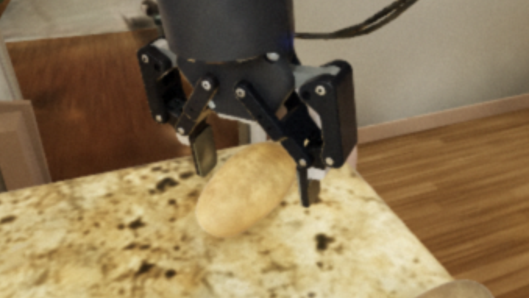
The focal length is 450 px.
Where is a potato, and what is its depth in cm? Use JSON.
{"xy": [217, 211], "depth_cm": 29.6}
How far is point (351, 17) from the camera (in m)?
1.83
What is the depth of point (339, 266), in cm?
29.2
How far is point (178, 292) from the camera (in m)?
0.27
